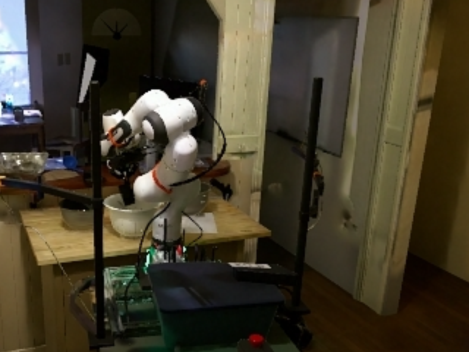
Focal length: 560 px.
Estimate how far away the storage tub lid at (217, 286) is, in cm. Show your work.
True span ≈ 37.3 cm
Edges: (152, 289), (265, 284)
Span in the image = √((265 − 152)² + (289 − 284)²) = 113 px
Depth = focal length × true span ÷ span in the image = 560 × 37.3 ÷ 113 = 184.8 cm
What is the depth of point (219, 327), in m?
1.75
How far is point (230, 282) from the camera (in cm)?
185.6
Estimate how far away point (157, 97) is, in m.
1.87
